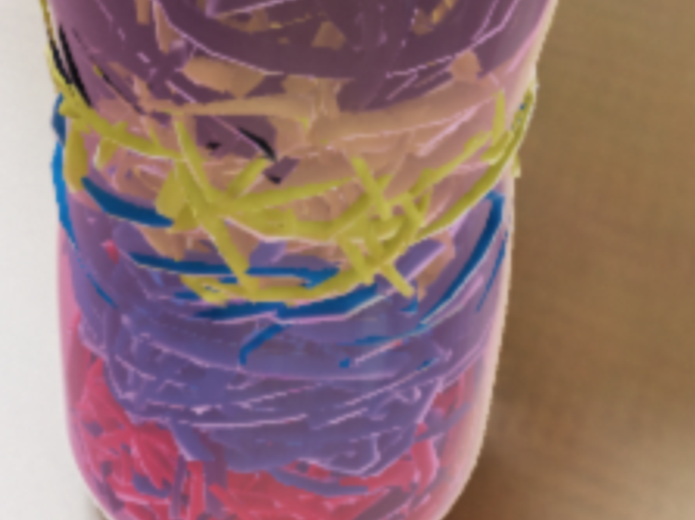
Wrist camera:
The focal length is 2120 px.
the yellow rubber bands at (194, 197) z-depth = 13.5 centimetres
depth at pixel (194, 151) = 13.1 centimetres
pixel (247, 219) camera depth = 13.5 centimetres
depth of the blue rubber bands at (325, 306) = 14.2 centimetres
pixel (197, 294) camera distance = 14.2 centimetres
